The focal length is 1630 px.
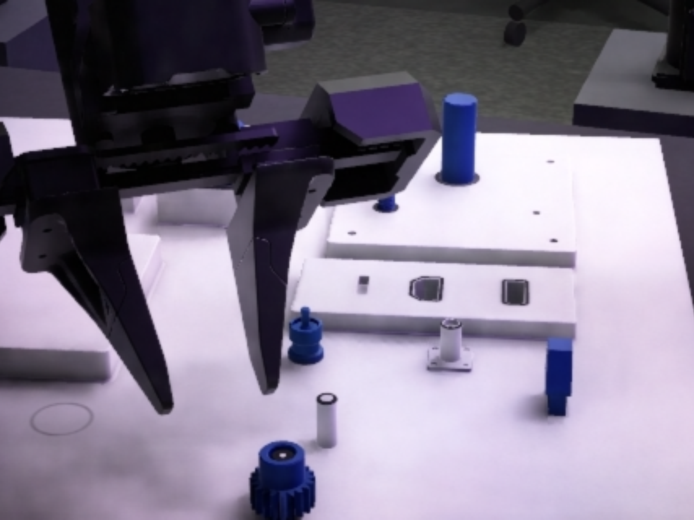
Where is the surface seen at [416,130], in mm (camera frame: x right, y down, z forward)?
(24, -44, 560)

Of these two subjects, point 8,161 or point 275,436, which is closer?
point 8,161

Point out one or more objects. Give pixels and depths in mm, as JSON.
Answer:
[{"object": "small blue block", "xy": [561, 346], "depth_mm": 603}, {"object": "blue cylinder", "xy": [455, 121], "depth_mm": 766}]

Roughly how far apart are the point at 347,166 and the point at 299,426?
9.8 centimetres

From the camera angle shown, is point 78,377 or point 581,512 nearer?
point 581,512

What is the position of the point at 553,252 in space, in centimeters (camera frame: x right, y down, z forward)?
(9.1, -0.3, 71.5)

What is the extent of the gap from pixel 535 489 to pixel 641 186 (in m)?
0.273

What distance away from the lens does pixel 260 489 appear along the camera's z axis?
0.549 m

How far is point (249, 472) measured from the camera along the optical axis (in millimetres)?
576

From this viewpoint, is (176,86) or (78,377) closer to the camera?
(176,86)

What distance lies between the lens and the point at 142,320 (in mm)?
533

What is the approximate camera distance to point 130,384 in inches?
24.82

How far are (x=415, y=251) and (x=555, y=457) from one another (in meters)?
0.162

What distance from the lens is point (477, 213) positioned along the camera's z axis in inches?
29.52

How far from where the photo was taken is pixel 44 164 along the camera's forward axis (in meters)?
0.533

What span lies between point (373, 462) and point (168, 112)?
0.473 ft

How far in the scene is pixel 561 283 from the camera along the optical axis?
27.04 inches

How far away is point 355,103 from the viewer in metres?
0.558
